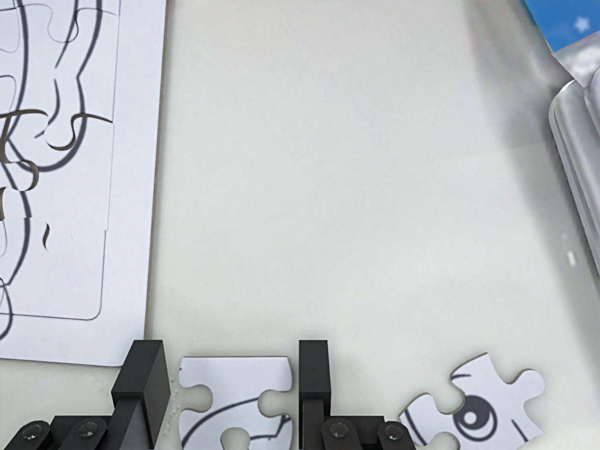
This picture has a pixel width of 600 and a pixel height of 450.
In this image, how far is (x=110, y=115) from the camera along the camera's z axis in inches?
5.32

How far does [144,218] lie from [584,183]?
0.385 feet

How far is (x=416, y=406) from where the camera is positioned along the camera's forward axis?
0.458 feet

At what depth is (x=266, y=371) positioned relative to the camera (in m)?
0.14

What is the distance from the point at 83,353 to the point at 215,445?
0.04 meters

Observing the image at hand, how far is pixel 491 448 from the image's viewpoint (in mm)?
140

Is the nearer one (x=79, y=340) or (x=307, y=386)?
(x=307, y=386)

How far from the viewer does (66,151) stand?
13.6 centimetres

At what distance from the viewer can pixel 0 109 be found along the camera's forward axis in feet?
0.44

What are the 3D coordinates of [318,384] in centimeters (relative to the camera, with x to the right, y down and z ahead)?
(0.4, 3.4, 10.8)

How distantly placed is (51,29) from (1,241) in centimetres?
5.9

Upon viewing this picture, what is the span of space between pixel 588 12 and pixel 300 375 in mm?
112

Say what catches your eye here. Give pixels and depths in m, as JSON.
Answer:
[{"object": "white eye jigsaw tile", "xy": [486, 412], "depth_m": 0.140}]

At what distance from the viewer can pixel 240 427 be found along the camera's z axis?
140 millimetres

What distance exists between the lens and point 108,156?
136mm

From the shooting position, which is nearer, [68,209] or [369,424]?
[369,424]

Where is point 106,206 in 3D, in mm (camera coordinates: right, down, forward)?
(-52, -5, 136)
